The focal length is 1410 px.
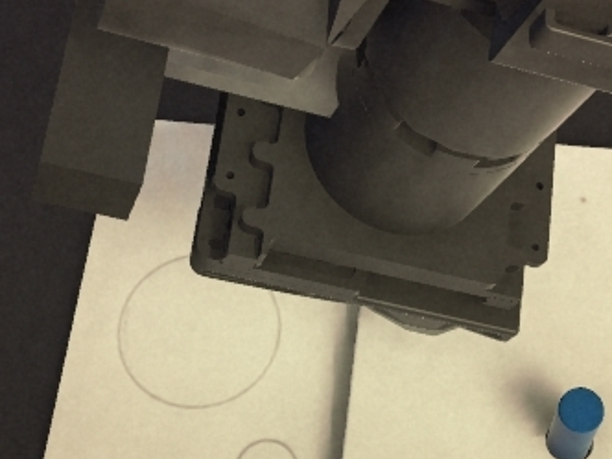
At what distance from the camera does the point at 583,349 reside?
0.52 meters

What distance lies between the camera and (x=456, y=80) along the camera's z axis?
0.32 metres

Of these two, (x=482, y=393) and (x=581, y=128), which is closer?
(x=482, y=393)

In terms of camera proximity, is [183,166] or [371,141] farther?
[183,166]

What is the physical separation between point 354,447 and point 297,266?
0.13 metres

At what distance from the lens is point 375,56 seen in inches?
13.42

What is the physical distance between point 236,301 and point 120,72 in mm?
208

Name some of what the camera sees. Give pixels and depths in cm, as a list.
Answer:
- blue peg [570,443]: 48.2 cm

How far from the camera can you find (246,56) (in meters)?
0.32

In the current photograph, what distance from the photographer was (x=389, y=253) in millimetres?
392

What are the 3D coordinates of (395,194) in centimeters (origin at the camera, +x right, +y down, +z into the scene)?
(2.4, -0.9, 37.2)

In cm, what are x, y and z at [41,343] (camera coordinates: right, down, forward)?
(-10.3, 4.5, 55.6)

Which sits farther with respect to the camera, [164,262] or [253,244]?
[164,262]

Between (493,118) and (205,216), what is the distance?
106 millimetres

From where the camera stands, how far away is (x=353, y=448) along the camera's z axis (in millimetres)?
508

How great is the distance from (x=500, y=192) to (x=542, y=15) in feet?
0.50

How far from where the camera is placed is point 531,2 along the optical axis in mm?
267

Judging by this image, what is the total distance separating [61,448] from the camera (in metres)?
0.53
